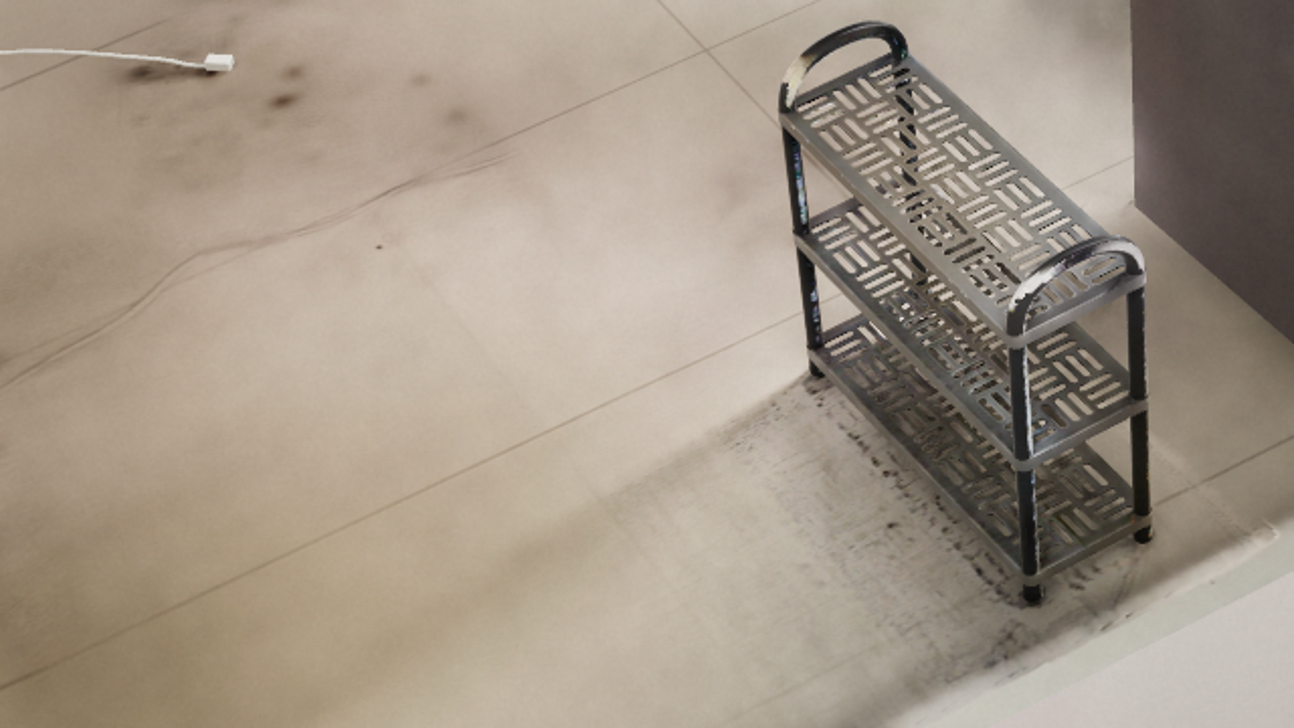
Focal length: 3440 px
Would you mind estimating how wide the grey shoe rack is?
A. 0.23m B. 1.21m C. 0.40m D. 0.70m
D
